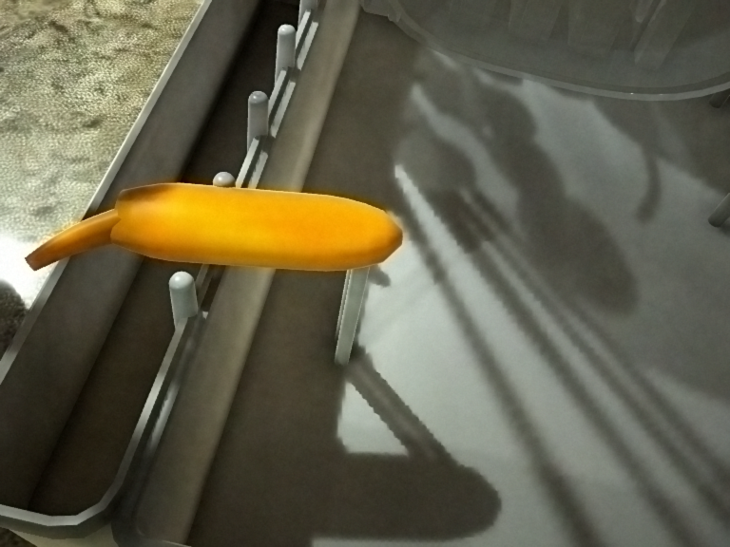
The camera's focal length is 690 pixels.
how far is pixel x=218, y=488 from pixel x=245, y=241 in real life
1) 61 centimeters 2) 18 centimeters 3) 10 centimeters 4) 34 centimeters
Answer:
3)
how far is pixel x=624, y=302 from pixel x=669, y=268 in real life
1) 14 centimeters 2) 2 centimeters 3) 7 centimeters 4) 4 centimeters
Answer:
4)
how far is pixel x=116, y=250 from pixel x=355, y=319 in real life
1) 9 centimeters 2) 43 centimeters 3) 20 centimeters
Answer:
1)
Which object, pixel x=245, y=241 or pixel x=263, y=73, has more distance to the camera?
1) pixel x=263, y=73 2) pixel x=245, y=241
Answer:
1)
